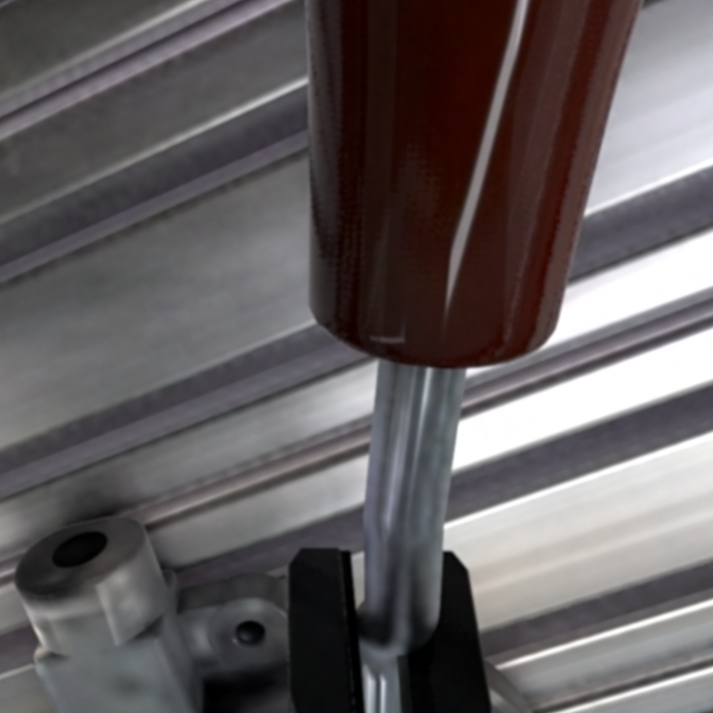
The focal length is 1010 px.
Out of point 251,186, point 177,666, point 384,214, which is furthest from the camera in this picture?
point 177,666

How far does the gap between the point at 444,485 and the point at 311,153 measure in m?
0.044

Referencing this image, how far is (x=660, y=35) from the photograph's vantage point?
157 mm

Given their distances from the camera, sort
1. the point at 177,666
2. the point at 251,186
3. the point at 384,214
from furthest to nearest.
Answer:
the point at 177,666
the point at 251,186
the point at 384,214

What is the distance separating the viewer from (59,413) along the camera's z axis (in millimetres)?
188

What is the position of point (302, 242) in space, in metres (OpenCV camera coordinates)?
(-0.009, -0.020, 0.173)

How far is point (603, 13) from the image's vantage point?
0.086 meters

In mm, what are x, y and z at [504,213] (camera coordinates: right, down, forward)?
(14, -13, 93)

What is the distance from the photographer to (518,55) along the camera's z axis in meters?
0.085

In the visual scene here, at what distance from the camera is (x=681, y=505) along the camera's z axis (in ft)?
0.655

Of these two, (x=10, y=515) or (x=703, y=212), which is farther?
(x=10, y=515)

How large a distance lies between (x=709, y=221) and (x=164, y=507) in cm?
11.5

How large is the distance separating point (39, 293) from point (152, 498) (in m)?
0.047

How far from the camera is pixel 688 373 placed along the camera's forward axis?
0.186 m

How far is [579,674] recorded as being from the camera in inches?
8.67

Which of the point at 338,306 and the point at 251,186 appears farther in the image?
the point at 251,186

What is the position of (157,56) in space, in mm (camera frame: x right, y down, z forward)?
(-32, -48, 158)

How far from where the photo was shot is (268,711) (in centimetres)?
20.0

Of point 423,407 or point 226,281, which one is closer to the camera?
point 423,407

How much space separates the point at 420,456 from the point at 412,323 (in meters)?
0.023

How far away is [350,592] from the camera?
161 millimetres

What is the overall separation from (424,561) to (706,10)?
95mm
